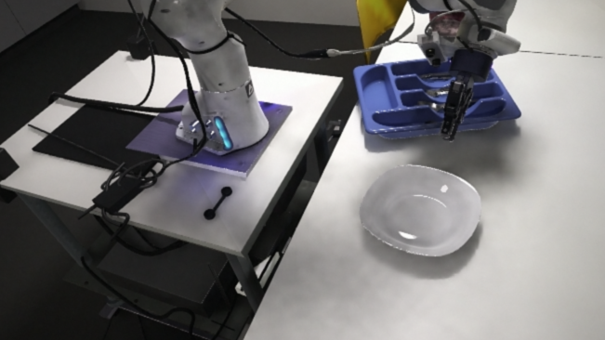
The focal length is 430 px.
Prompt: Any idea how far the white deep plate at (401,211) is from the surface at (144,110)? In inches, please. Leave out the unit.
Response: 28

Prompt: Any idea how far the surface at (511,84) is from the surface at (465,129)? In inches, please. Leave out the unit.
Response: 9

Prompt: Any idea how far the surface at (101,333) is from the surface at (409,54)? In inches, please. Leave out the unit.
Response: 56

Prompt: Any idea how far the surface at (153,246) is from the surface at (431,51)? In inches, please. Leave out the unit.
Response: 37

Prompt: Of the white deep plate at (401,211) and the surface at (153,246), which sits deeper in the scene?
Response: surface at (153,246)

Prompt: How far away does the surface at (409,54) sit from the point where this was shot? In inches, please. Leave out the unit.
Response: 49

